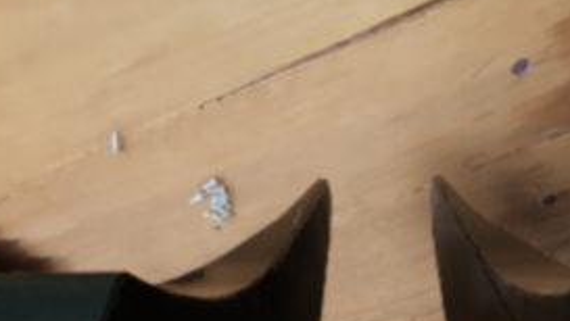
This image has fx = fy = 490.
Operator: Relative to the camera, is point (408, 124) farther off than point (389, 297)?
Robot: nope
Operator: How far back from point (207, 32) is point (255, 149) along the optical axis in centimetres?
Robot: The camera's distance to point (255, 149) is greater than its distance to point (207, 32) by 3.7 cm.
Operator: What is the depth value of point (391, 305) in centimetres?
Robot: The estimated depth of point (391, 305) from the camera is 31.5 cm.
Operator: What's the distance to point (241, 126) from the camera position in centimetres?
Robot: The photo places point (241, 126) at a depth of 21.8 cm.
Operator: Please tell me the depth of point (168, 117) as seen from the camera. [centimetres]
Robot: As far as I can tell, point (168, 117) is 21.6 cm from the camera.
